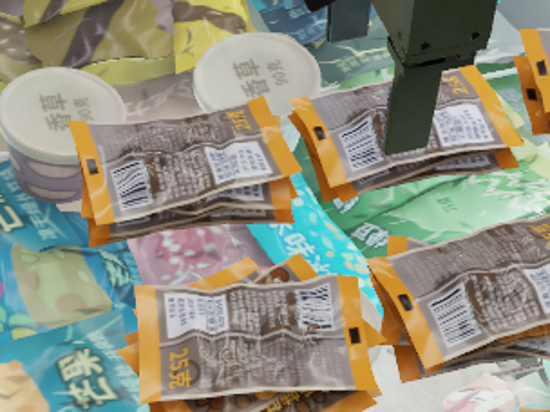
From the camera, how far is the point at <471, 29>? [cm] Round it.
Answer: 71 cm.
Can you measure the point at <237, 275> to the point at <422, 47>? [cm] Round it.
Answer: Just about 17 cm.
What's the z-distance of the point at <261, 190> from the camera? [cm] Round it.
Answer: Around 82 cm.
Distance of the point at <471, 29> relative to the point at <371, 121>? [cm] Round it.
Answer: Looks like 14 cm.
